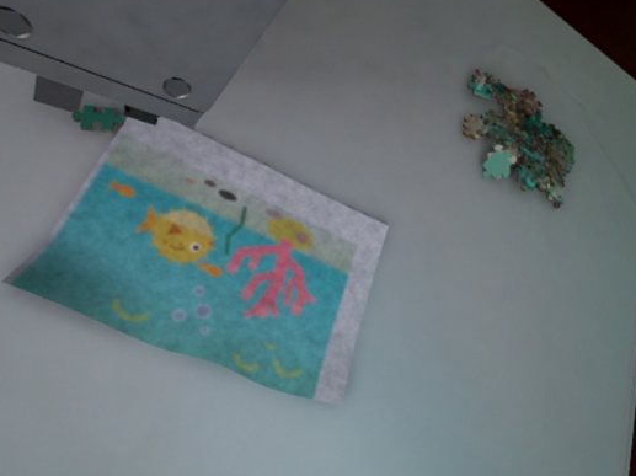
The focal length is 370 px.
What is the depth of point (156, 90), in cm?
7.6
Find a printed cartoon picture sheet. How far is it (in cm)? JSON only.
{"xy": [228, 257], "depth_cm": 17.5}
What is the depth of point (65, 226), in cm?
15.6
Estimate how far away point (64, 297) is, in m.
0.144
